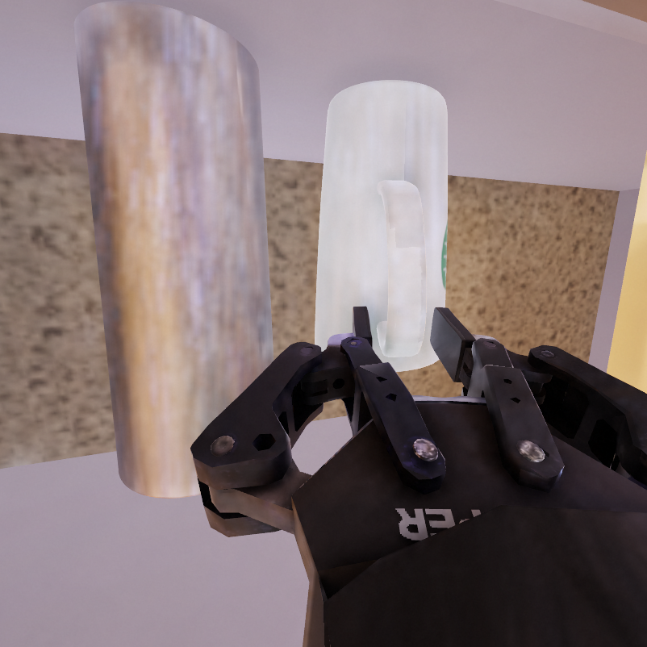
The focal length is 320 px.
Determine whether the spot at pixel (432, 167) or the silver flask at (149, 241) is closer to the camera.
silver flask at (149, 241)

Tell me the distance from the camera to the spot at pixel (394, 308). Answer in m. Digits only.
0.127

How far does the spot at pixel (257, 85) lie from the point of view of this shot, in m? Digits only.
0.140

The spot at pixel (394, 308) and the spot at pixel (106, 5): distance, in m? Digits only.
0.144

Say the depth of the spot at pixel (106, 5). Answer in m. Digits only.
0.107

Length of the straight line joining the spot at pixel (183, 476) and the silver flask at (149, 241), in m? Digits only.
0.100

Would the spot at pixel (167, 497) be more than 0.074 m from the camera in this shot? (Y/N)
Y.

Find the distance between the spot at pixel (183, 476) and the camera. Answer in m. Digits only.
0.146

